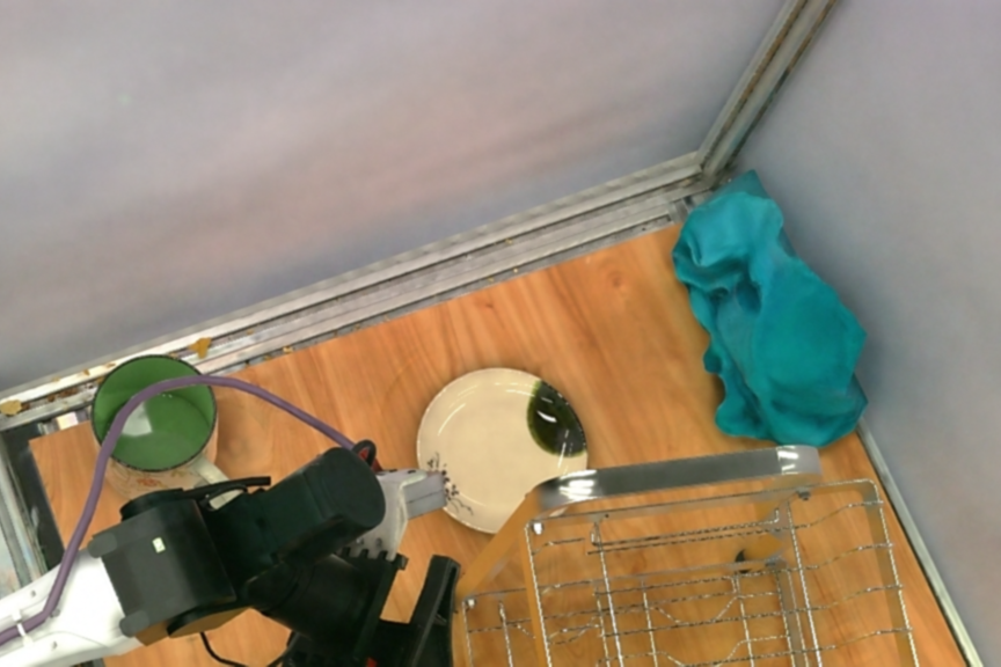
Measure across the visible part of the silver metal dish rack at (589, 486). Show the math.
Actual size ≈ 31.0 cm
Edges: (478, 555), (893, 555)
Size in pixels = 893 - 478 = 415 px
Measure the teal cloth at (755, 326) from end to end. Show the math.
Actual size ≈ 23.5 cm
Edges: (684, 223), (834, 441)
Size in pixels = sqrt((834 - 684)^2 + (441 - 223)^2) = 265 px
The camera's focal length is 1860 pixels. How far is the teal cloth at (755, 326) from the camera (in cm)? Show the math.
Depth = focal length * actual size / size in pixels = 1860 * 23.5 / 265 = 164.9 cm
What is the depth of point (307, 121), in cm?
139.9
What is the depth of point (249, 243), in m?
1.59
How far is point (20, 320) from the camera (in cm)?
154.8
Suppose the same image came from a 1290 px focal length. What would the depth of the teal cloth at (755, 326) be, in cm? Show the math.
Depth = focal length * actual size / size in pixels = 1290 * 23.5 / 265 = 114.4 cm
